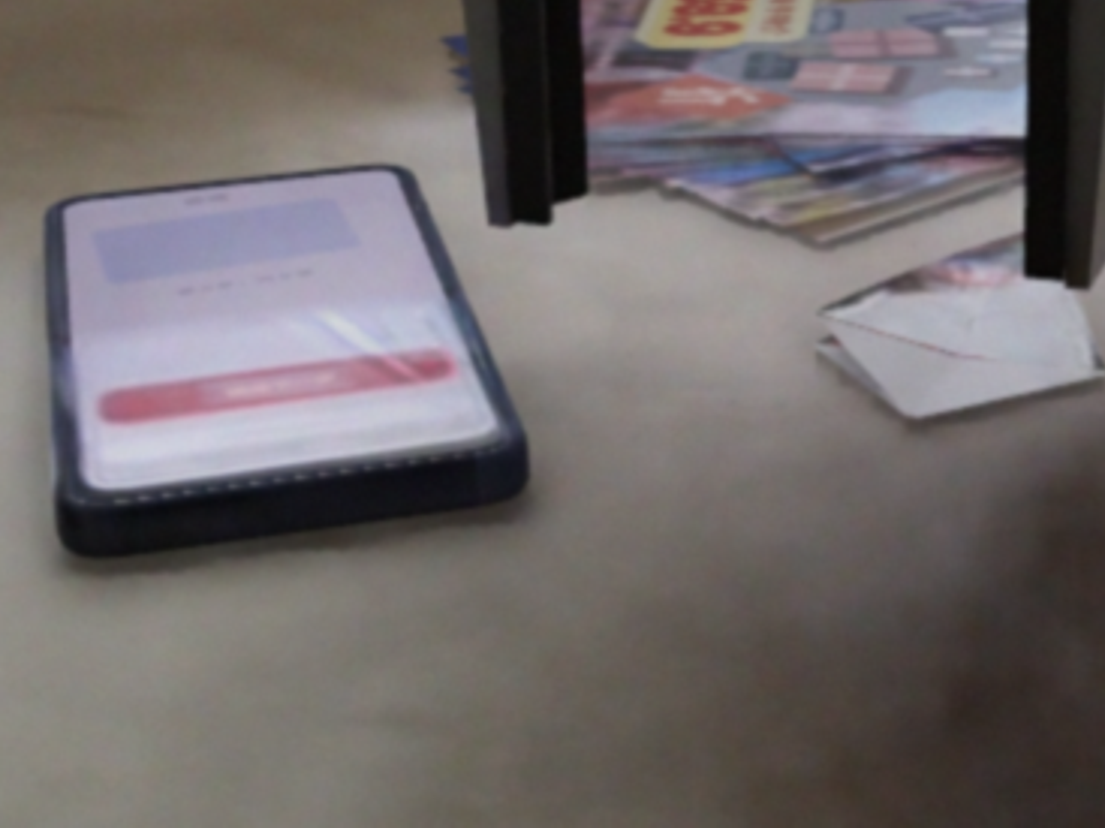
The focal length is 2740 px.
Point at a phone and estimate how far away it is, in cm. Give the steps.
Position in the image: (245, 398)
Edges: (48, 382), (481, 333)
Size in the image = √((481 - 48)² + (382 - 333)²) = 436 px
True size ≈ 7.9 cm
Distance = focal length · true size / size in the image = 2740 · 7.9 / 436 = 49.6 cm
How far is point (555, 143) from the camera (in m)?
0.52
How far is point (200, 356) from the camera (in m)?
0.51
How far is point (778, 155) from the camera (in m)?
0.63
